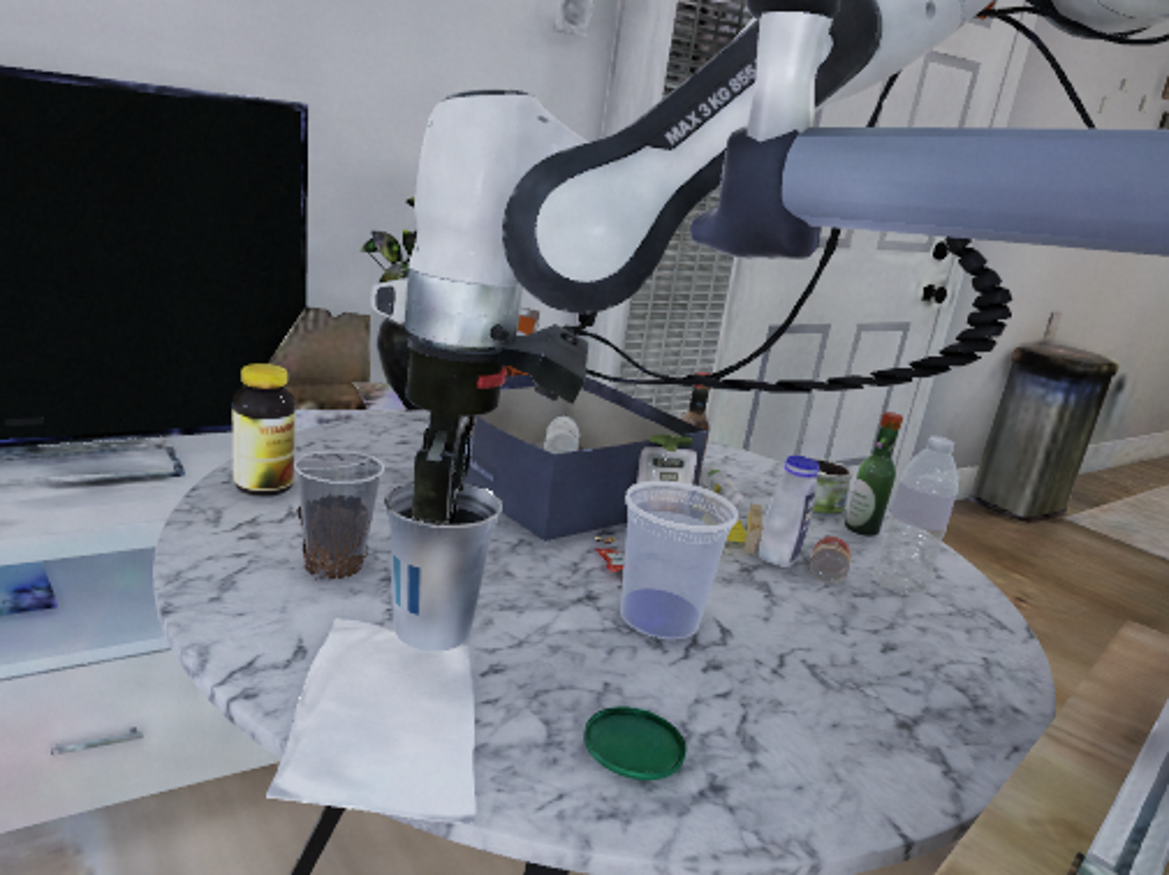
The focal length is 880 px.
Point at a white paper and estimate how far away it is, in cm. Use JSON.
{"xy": [376, 748], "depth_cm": 70.5}
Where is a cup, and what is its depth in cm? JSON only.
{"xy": [431, 561], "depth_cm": 69.5}
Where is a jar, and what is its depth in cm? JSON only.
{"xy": [267, 447], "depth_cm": 110.4}
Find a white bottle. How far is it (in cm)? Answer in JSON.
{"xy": [785, 552], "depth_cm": 109.5}
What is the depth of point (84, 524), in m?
1.290
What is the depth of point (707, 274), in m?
2.230
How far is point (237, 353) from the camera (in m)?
1.565
